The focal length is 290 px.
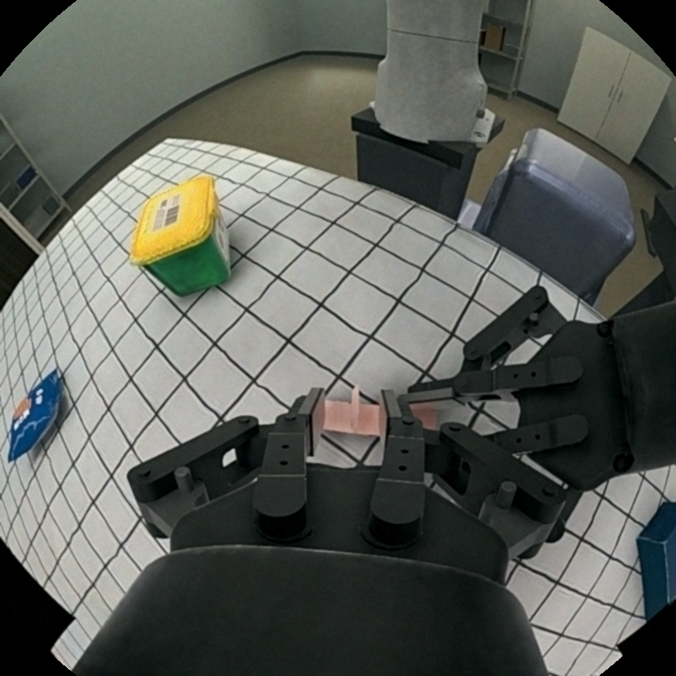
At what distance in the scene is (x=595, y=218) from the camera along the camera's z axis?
9.67 inches

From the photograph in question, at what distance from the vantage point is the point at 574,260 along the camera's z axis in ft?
1.02

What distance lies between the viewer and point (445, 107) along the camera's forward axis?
0.26 metres

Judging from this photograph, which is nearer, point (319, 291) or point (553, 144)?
point (319, 291)

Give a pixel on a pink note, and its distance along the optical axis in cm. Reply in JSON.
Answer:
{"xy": [340, 411], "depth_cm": 18.6}

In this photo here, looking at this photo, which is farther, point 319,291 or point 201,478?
point 319,291

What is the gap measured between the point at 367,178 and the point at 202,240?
1.045ft

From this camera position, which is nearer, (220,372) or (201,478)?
(201,478)

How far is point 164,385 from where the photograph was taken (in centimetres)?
20.8

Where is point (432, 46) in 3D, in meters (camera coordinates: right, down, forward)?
(0.101, -0.311, 0.191)

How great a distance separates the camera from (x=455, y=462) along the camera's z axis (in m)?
0.10

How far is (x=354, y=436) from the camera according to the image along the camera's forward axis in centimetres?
18.4

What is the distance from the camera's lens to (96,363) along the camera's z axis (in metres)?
0.22

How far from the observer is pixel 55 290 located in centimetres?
27.8

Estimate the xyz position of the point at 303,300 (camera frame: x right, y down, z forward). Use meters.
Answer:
(-0.027, -0.030, 0.230)

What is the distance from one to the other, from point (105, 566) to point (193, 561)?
0.903 feet

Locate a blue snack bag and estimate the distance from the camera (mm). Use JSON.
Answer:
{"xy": [24, 436], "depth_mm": 162}

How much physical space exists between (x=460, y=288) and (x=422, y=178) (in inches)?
8.20

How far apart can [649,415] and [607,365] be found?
38 millimetres
